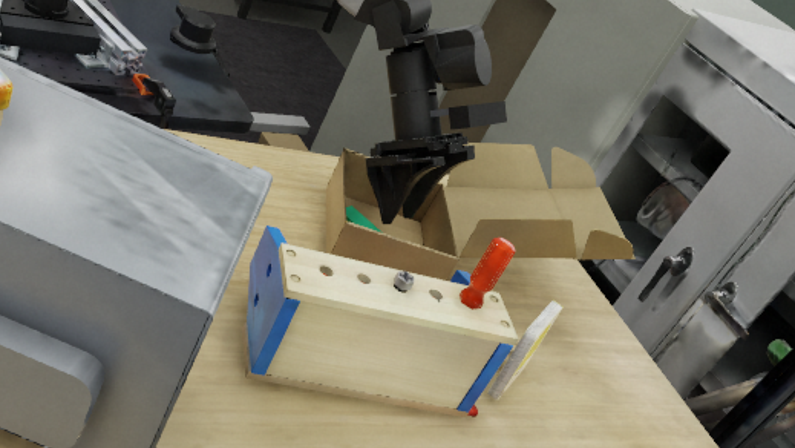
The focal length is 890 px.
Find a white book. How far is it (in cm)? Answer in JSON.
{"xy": [533, 338], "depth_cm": 94.9}
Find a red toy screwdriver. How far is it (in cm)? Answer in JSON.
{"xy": [495, 253], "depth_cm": 87.5}
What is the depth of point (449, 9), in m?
2.253
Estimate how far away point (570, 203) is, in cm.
118.6
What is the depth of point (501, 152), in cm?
123.3
